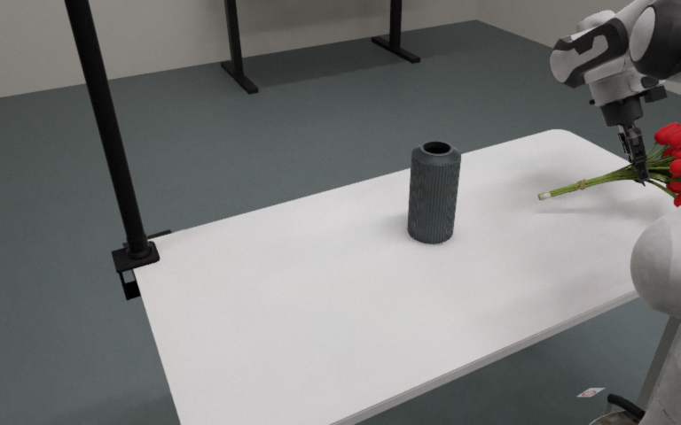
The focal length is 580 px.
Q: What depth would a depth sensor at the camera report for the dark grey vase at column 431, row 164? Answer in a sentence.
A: Seen from the camera, the dark grey vase at column 431, row 164 lies at a depth of 109.1 centimeters.
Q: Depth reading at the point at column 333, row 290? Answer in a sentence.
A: Seen from the camera, the point at column 333, row 290 lies at a depth of 107.5 centimeters.
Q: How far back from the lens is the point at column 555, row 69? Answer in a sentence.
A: The image puts the point at column 555, row 69 at a depth of 111.6 centimeters.
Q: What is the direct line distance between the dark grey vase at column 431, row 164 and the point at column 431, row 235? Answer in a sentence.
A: As the crow flies, the dark grey vase at column 431, row 164 to the point at column 431, row 235 is 16.2 centimeters.
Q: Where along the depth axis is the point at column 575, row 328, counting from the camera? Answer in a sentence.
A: The camera is separated from the point at column 575, row 328 by 203.5 centimeters.
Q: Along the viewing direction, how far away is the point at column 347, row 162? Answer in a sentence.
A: The distance from the camera to the point at column 347, row 162 comes out to 309.6 centimeters.
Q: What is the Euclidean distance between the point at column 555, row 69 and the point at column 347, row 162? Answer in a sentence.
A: From the point at column 555, row 69 to the point at column 347, row 162 it is 201.5 centimeters.
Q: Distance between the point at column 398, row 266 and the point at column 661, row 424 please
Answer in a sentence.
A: As the crow flies, the point at column 398, row 266 to the point at column 661, row 424 is 54.3 centimeters.
